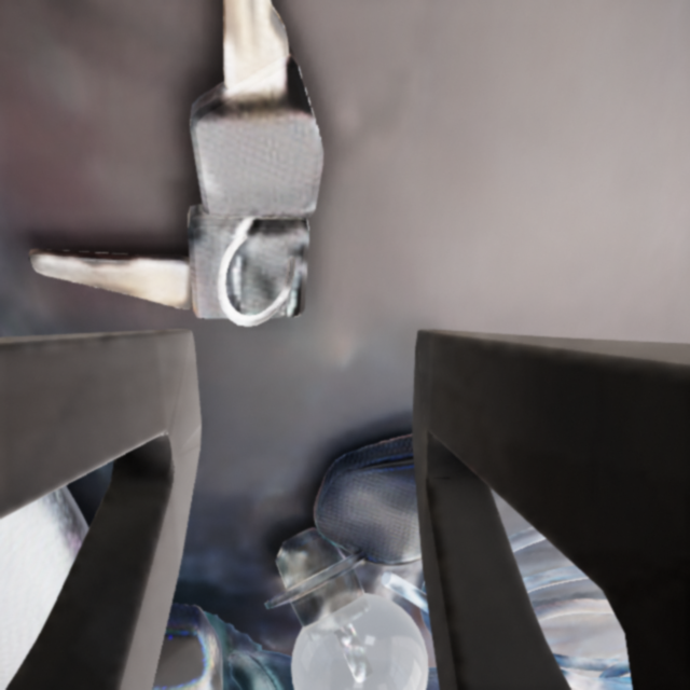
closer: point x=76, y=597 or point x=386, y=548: point x=76, y=597
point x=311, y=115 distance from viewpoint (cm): 11.1
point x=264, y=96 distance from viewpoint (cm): 10.8
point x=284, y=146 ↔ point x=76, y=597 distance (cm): 7.1
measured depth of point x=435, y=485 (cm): 7.5
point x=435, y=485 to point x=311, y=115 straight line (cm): 6.2
